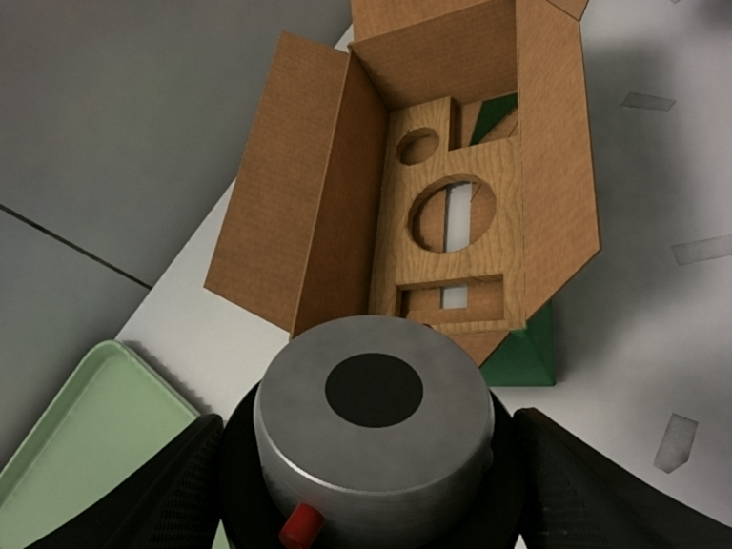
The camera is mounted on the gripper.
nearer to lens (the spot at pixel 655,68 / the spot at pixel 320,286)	The spot at pixel 320,286
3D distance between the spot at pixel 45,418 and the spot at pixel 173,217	216 millimetres
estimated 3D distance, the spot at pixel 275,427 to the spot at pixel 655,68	384 millimetres
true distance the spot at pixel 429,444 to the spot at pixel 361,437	11 millimetres
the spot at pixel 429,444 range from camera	81 millimetres
